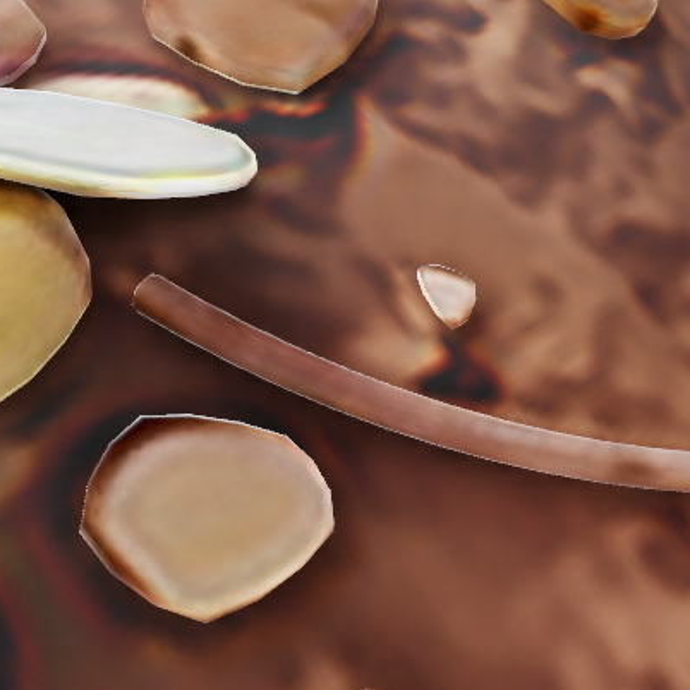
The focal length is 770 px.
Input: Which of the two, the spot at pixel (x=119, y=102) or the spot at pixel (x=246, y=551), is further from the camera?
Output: The spot at pixel (x=119, y=102).
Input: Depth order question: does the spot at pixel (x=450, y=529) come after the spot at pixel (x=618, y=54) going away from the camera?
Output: no
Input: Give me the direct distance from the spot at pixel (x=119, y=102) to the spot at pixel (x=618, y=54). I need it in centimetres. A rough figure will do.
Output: 10cm
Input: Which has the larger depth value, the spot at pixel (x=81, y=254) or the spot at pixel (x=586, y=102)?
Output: The spot at pixel (x=586, y=102) is further.
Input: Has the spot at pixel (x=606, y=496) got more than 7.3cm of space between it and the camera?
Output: yes
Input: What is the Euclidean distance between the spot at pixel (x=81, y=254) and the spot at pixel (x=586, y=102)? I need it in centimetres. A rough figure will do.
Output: approx 10cm
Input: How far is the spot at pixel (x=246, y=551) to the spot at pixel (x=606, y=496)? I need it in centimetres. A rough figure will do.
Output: Around 5cm.
